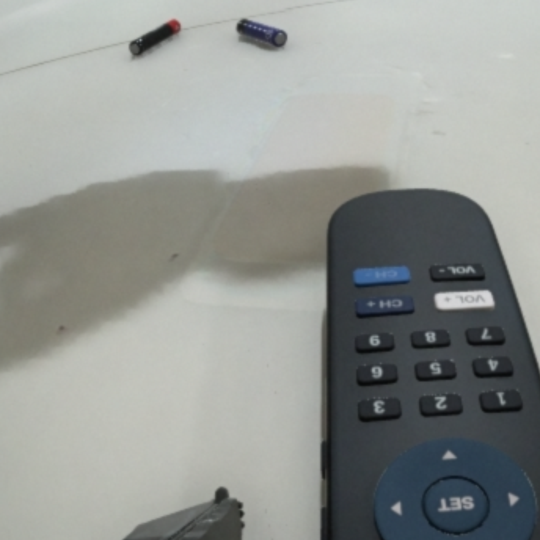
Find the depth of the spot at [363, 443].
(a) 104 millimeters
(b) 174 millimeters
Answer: (a) 104 millimeters
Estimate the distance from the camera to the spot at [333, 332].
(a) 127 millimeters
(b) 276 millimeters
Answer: (a) 127 millimeters
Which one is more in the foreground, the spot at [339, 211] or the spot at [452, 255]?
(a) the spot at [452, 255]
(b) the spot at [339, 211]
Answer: (a) the spot at [452, 255]
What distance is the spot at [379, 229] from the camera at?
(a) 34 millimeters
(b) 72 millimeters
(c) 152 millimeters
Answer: (c) 152 millimeters
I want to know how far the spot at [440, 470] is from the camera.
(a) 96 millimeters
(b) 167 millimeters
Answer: (a) 96 millimeters
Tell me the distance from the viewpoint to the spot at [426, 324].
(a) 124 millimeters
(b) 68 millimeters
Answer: (a) 124 millimeters
